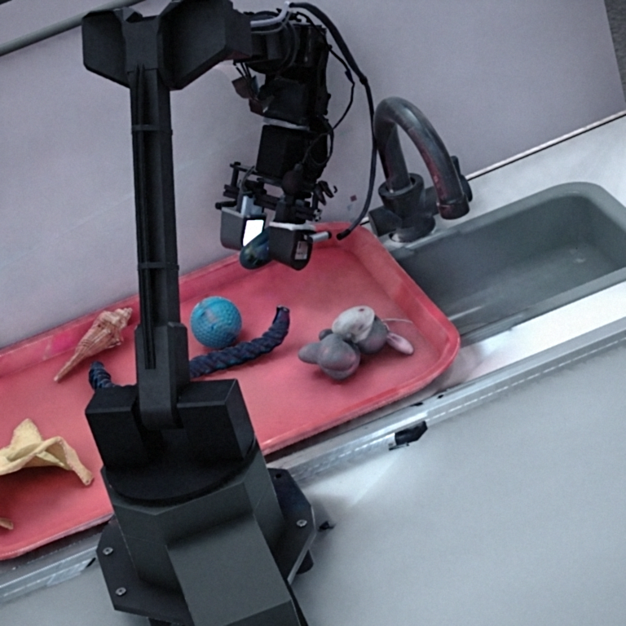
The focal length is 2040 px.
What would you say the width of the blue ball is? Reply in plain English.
The blue ball has a width of 0.04 m.
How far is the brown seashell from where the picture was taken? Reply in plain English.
The depth at the brown seashell is 1.66 m.
